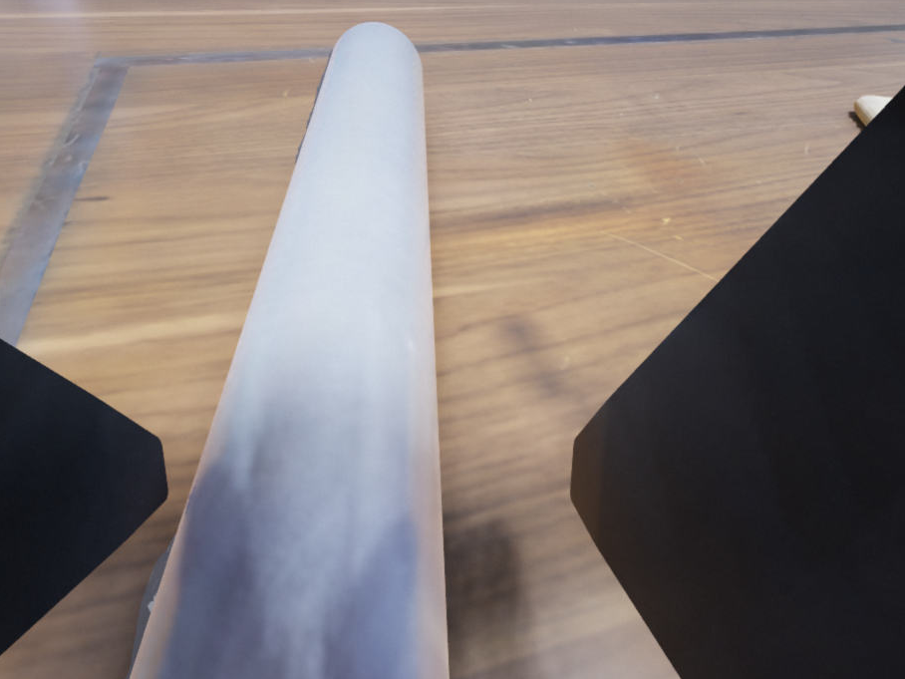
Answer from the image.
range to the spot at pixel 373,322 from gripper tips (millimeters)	28
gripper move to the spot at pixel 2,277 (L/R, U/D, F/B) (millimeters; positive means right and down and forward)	(-133, -27, 83)
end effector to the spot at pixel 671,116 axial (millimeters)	223
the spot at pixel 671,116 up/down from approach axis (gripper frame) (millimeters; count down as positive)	-109
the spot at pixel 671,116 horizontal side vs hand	right
